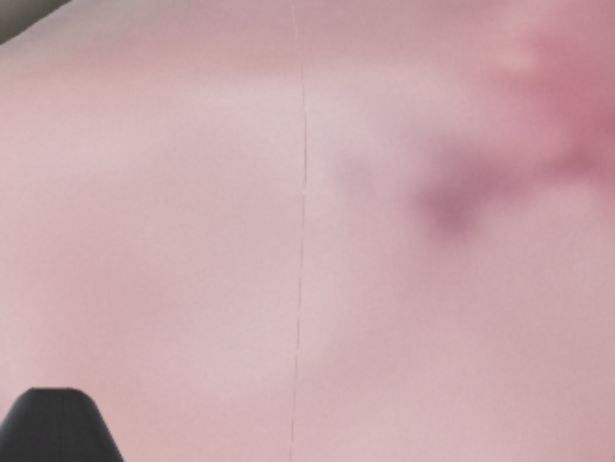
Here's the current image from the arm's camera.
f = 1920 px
The camera sees the spot at pixel <262, 346> at a depth of 0.167 metres.
The spot at pixel <185, 143> and the spot at pixel <352, 231> sit about 0.016 metres from each other.
By my estimate, the spot at pixel <352, 231> is 0.163 metres from the camera.
A straight line from the spot at pixel <141, 408> to the spot at pixel <262, 346> would be 0.013 metres long.
The distance between the lens and the spot at pixel <557, 199> is 0.162 metres.
The spot at pixel <595, 414> and the spot at pixel <365, 133> sit about 0.031 metres from each other.
